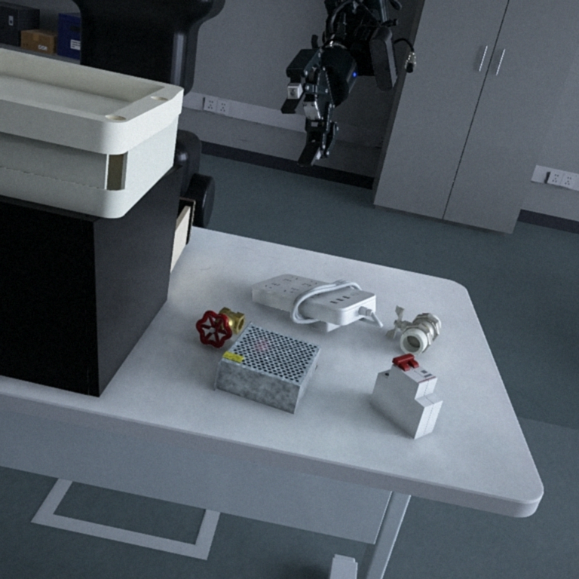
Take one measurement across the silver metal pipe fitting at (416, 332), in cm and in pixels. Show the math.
Physical size ≈ 6.5 cm
Opposite edges: (393, 323), (434, 339)
Size in the image = √((434 − 393)² + (339 − 323)²) = 44 px
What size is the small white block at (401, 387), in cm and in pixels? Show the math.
Physical size ≈ 8.4 cm
Opposite edges: (381, 371), (437, 416)
Size in the image = √((437 − 381)² + (416 − 371)²) = 72 px
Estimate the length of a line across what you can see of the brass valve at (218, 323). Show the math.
Physical size ≈ 4.7 cm
Opposite edges: (205, 311), (231, 336)
Size in the image = √((231 − 205)² + (336 − 311)²) = 36 px
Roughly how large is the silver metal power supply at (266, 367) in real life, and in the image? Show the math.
Physical size ≈ 10.9 cm
Opposite edges: (224, 353), (309, 382)
Size in the image = √((309 − 224)² + (382 − 353)²) = 90 px
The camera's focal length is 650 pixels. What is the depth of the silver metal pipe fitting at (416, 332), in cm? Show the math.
Distance from the camera = focal length × physical size / size in the image = 650 × 6.5 / 44 = 96.0 cm
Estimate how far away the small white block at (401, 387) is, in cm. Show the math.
Distance from the camera = focal length × physical size / size in the image = 650 × 8.4 / 72 = 75.8 cm
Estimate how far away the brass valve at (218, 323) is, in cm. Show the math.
Distance from the camera = focal length × physical size / size in the image = 650 × 4.7 / 36 = 84.9 cm
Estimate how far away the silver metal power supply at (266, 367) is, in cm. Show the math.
Distance from the camera = focal length × physical size / size in the image = 650 × 10.9 / 90 = 78.7 cm
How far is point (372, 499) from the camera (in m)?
1.054
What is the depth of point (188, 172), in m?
1.383
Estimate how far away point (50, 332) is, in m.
0.698
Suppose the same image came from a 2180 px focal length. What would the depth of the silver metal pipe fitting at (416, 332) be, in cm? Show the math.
Distance from the camera = focal length × physical size / size in the image = 2180 × 6.5 / 44 = 322.0 cm
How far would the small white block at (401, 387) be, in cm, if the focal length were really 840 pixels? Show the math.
Distance from the camera = focal length × physical size / size in the image = 840 × 8.4 / 72 = 98.0 cm
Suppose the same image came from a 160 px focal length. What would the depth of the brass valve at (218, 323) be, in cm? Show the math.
Distance from the camera = focal length × physical size / size in the image = 160 × 4.7 / 36 = 20.9 cm
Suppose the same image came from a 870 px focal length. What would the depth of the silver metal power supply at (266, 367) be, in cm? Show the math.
Distance from the camera = focal length × physical size / size in the image = 870 × 10.9 / 90 = 105.4 cm
